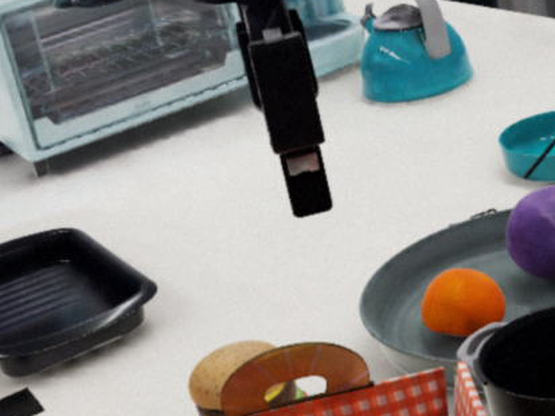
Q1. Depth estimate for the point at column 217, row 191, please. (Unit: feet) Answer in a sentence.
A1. The camera sees the point at column 217, row 191 at a depth of 4.7 ft.

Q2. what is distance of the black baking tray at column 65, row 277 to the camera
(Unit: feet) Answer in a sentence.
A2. The black baking tray at column 65, row 277 lies at roughly 4.3 ft from the camera.

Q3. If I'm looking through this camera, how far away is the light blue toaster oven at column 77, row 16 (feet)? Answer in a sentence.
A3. The distance from the camera to the light blue toaster oven at column 77, row 16 is 5.1 ft.

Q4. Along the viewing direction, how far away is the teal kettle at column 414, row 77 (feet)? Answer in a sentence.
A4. From the look of it, the teal kettle at column 414, row 77 is 5.1 ft from the camera.

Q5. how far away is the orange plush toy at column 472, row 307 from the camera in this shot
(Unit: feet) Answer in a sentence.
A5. The orange plush toy at column 472, row 307 is at a depth of 3.3 ft.

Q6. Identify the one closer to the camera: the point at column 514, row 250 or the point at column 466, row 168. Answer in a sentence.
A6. Looking at the point at column 514, row 250 and the point at column 466, row 168, what sits nearer the lens is the point at column 514, row 250.

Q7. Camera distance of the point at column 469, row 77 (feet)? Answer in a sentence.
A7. The picture puts the point at column 469, row 77 at a depth of 5.2 ft.

